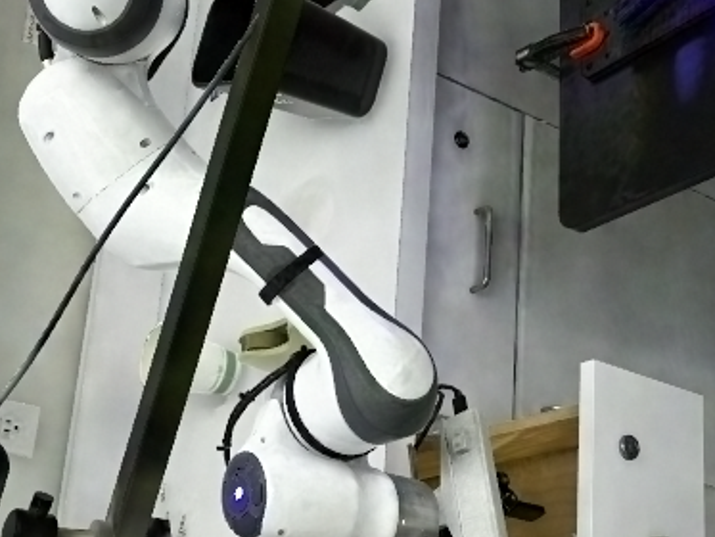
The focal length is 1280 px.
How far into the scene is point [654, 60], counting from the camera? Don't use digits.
one hundred twenty-four centimetres
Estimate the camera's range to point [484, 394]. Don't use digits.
one hundred forty-seven centimetres
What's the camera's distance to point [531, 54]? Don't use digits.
one hundred thirty-three centimetres
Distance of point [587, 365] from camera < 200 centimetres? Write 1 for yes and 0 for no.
1
